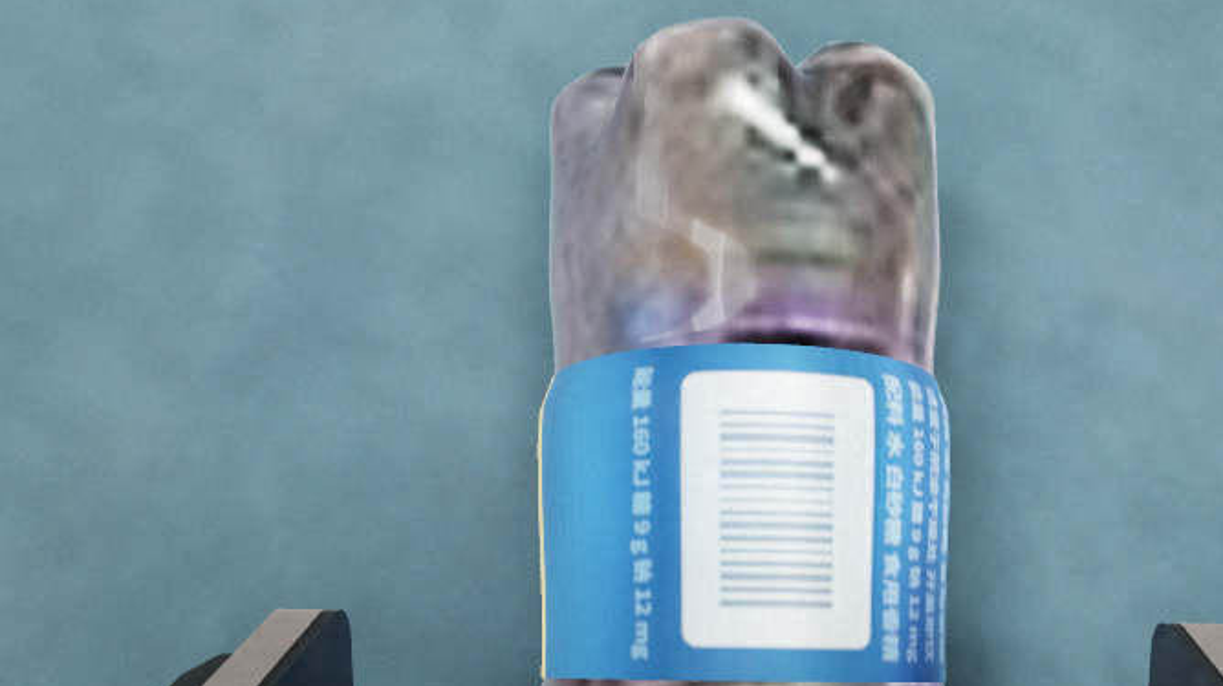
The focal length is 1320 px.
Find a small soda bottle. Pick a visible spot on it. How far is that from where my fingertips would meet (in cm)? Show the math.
Where the fingertips would meet: at (745, 676), depth ≈ 14.7 cm
Small soda bottle: at (804, 425), depth ≈ 16.0 cm
Forward = object depth - fingertip depth = 16.0 - 14.7 = 1.3 cm
Right of the fingertips ≈ 0.8 cm
Down from the fingertips ≈ -2.7 cm
Straight-line distance = √(forward² + right² + down²) = √(1.3² + 0.8² + (-2.7)²) = 3.1 cm
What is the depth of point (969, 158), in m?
0.23
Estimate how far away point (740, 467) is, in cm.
15.8
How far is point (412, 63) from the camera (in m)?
0.24
